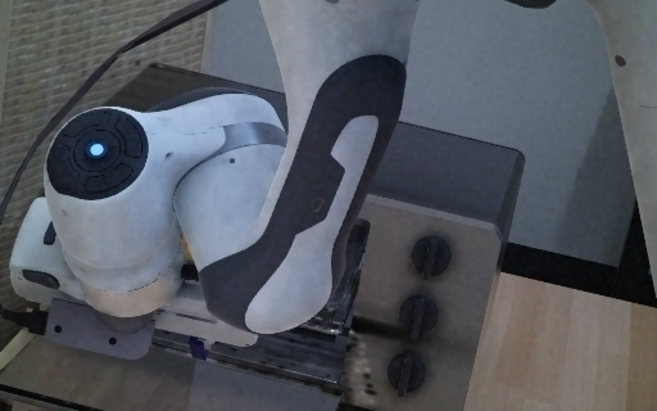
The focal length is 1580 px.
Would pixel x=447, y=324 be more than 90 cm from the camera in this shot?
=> yep
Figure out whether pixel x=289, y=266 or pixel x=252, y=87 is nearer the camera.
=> pixel x=289, y=266
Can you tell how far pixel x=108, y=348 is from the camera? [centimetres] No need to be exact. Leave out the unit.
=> 124
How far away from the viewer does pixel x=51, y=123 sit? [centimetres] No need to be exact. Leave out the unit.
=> 127
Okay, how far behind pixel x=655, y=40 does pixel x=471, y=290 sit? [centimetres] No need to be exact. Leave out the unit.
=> 66
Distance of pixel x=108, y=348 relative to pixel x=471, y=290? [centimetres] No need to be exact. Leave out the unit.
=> 36
